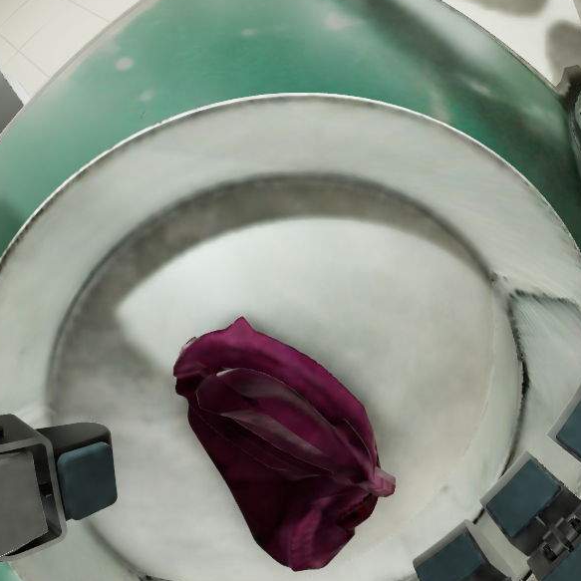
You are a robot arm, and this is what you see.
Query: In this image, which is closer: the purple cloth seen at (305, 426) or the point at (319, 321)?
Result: purple cloth seen at (305, 426)
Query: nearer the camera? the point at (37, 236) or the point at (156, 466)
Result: point at (37, 236)
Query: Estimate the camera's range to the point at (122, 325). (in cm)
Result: 13.0
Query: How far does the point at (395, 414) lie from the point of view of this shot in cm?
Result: 14.0
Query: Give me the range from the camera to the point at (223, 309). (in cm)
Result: 13.5
